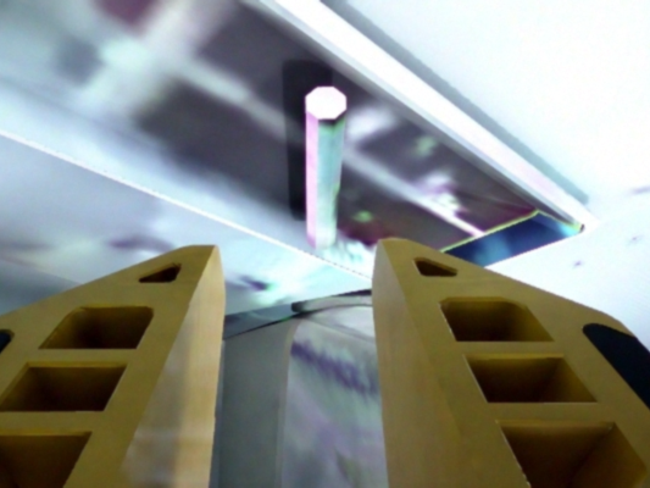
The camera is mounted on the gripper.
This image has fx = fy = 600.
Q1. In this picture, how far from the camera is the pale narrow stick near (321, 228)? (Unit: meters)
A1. 0.15 meters

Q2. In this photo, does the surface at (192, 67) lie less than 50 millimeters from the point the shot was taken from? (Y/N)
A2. N

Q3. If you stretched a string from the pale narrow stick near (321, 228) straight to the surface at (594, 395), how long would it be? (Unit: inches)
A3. 4 inches

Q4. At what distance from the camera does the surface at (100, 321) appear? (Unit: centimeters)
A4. 8 centimeters

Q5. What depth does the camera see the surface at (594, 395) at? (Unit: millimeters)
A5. 61 millimeters

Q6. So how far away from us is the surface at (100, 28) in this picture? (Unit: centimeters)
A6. 10 centimeters

